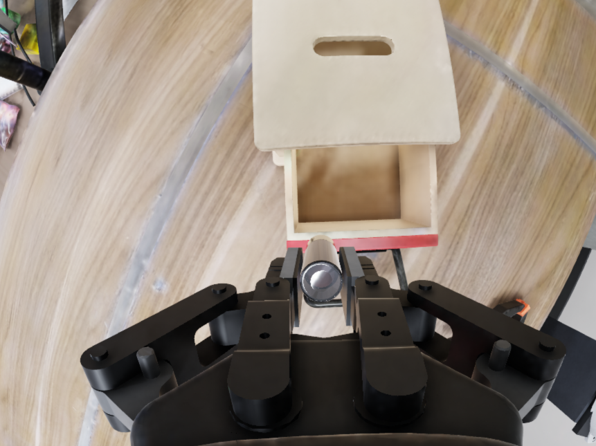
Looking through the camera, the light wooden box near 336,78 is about 0.216 metres away.
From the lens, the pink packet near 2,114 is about 0.447 metres away.
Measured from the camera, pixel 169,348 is 0.085 metres away.
